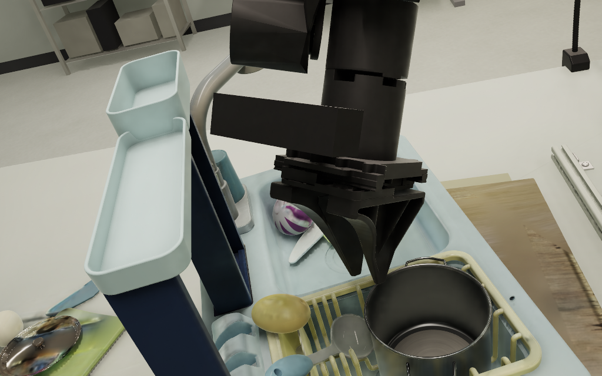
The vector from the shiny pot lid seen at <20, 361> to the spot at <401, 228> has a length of 19.1 inches.
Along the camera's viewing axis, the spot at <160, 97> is 17.1 inches out.
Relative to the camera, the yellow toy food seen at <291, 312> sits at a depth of 16.4 inches.
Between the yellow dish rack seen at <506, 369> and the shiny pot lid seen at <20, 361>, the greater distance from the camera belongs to the shiny pot lid.
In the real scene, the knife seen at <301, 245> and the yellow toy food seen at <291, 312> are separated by 7.7 inches, point to point.
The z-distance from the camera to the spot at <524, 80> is 36.5 inches.
